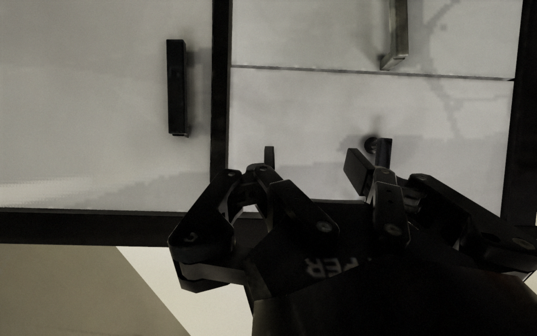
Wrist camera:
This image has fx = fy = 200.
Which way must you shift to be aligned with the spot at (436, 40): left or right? My answer: right.
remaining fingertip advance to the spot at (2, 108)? About 6.5 cm, forward only.
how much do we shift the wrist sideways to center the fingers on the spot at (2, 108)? 32.4 cm left, approximately.
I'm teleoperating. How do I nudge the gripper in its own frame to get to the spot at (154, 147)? The gripper should go 16.2 cm left, 1.5 cm down and 5.3 cm forward.
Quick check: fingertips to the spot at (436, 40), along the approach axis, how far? About 11.6 cm, forward only.
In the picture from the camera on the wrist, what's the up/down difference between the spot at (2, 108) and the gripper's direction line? Jog 2.5 cm up.
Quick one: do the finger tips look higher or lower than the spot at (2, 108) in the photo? In the photo, the finger tips appear lower than the spot at (2, 108).
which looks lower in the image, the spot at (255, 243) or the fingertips In the image, the spot at (255, 243) appears lower than the fingertips.
